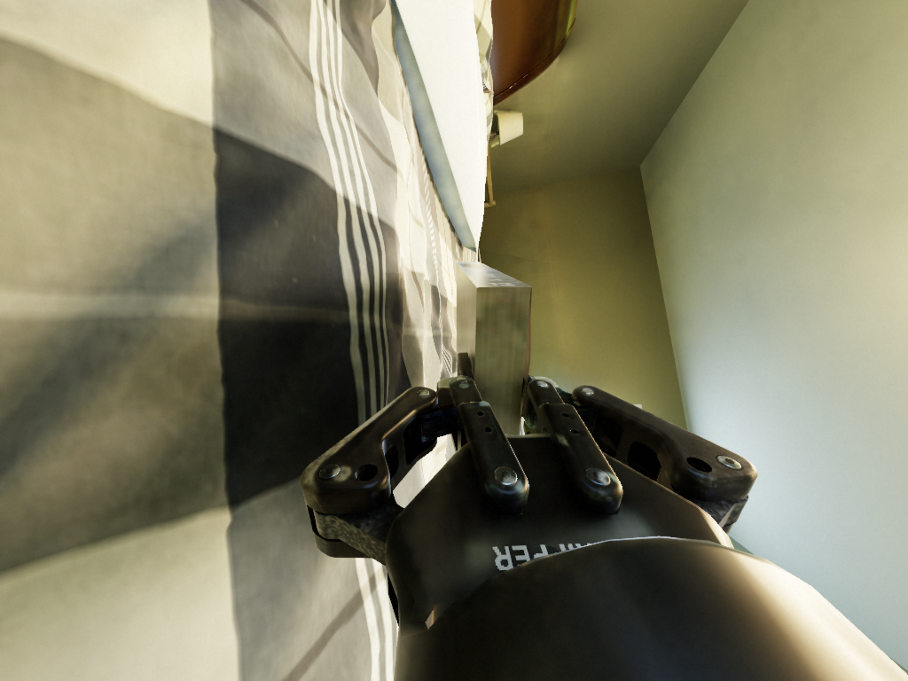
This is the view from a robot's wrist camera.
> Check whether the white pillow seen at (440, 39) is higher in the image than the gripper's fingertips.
yes
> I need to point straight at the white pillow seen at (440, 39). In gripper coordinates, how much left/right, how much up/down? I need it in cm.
left 1.9cm; up 31.6cm
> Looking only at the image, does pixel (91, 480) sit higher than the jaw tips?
no
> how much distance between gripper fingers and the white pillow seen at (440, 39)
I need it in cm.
44.7cm
